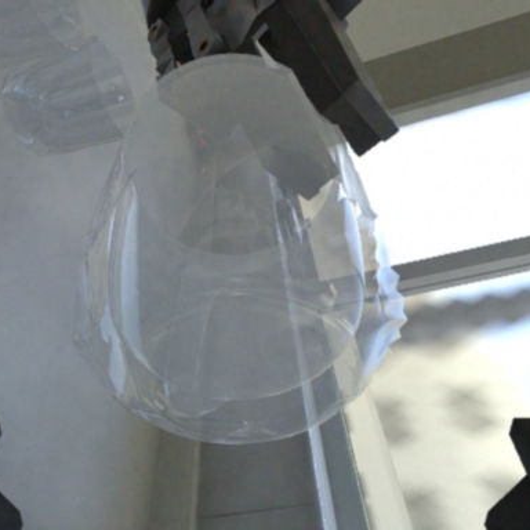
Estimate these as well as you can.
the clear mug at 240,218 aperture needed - 6.6 cm
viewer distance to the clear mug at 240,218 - 6.4 cm
